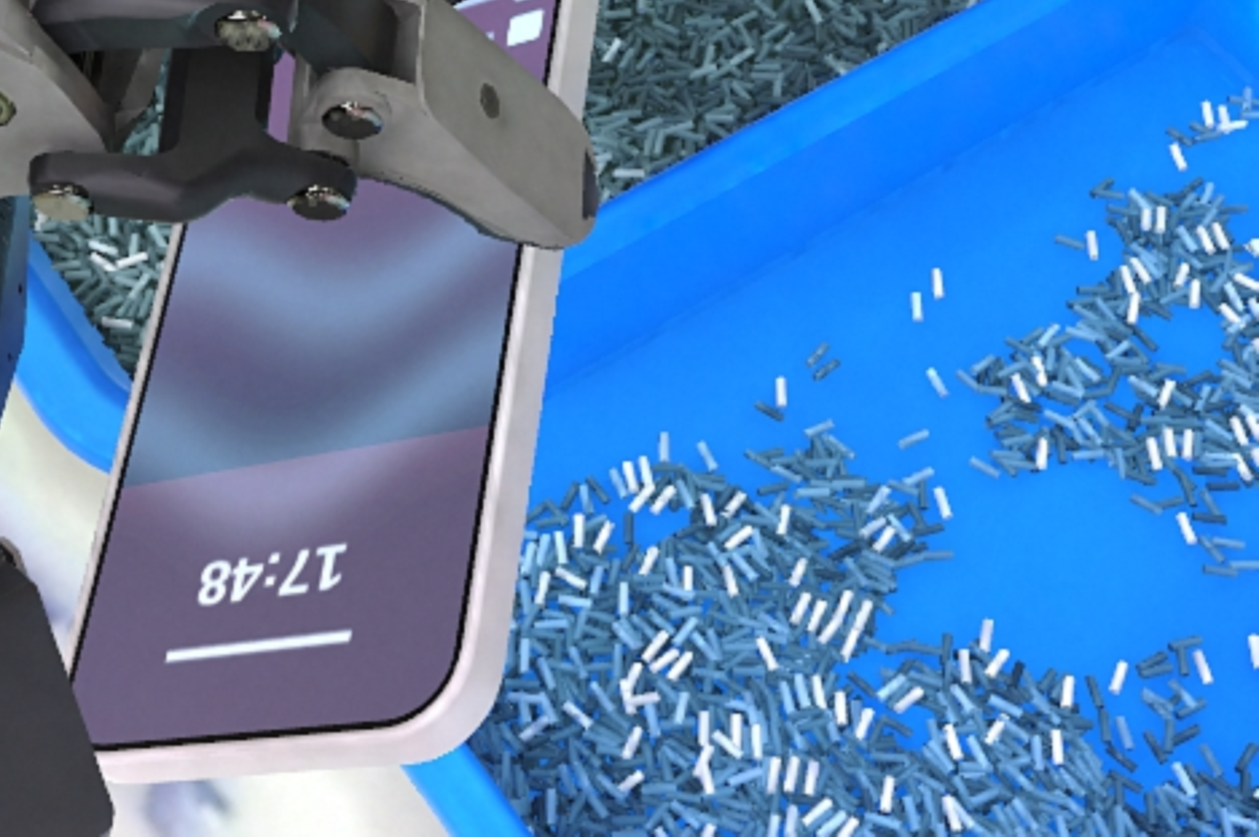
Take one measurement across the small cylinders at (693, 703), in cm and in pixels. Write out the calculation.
True span: about 4.9 cm
Endpoints: (601, 722), (786, 686)
Span in the image = sqrt((786 - 601)^2 + (722 - 686)^2) = 188 px
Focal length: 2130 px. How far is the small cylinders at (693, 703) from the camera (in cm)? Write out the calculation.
Depth = focal length * true span / span in the image = 2130 * 4.9 / 188 = 55.5 cm
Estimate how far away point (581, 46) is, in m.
0.364
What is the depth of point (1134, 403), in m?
0.597
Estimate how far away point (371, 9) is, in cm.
27.4
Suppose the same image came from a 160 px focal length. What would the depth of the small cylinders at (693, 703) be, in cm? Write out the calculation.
Depth = focal length * true span / span in the image = 160 * 4.9 / 188 = 4.2 cm
